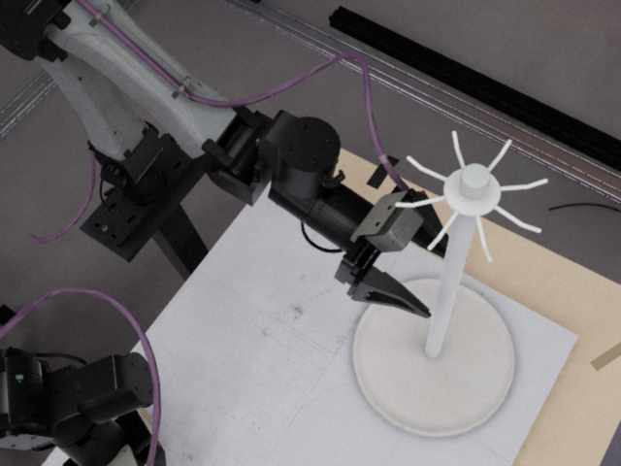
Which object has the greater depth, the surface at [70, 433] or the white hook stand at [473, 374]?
the white hook stand at [473, 374]
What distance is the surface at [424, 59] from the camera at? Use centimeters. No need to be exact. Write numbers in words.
one hundred ninety centimetres
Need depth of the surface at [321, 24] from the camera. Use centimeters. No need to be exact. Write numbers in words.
two hundred nine centimetres
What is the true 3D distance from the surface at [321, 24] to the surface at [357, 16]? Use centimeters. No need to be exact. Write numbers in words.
fourteen centimetres
